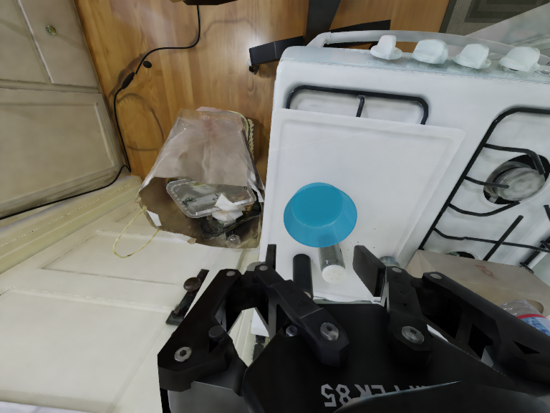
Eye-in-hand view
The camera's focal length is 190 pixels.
Q: How far should the hand move laterally to line up with the blue bowl at (315,209), in inches?
A: 1.7 inches right
Q: Which way is the point at (288,178) from the fingertips, left or right, and how far, in inches?
A: 0.3 inches left
Q: how far do I still have to push forward to be even with the blue bowl at (315,209)
Use inches.
A: 8.0 inches
Q: how much do we shift the wrist sideways to center the fingers on the point at (472,239)
Use inches.
A: 14.2 inches right
Q: Operator here: in the gripper camera, should I jog up or down to aim at the point at (288,178)?
A: Up
Q: How far left/right must the TCP travel to sit in line with the point at (385,236), in inches?
A: 7.2 inches right
Q: I need the approach-axis distance from the fingertips to the point at (472,239). Use inches.
A: 8.3 inches
Q: What's the forward offset of the point at (385,236) from the fingertips along the tool axis, in inches?
A: 8.1 inches
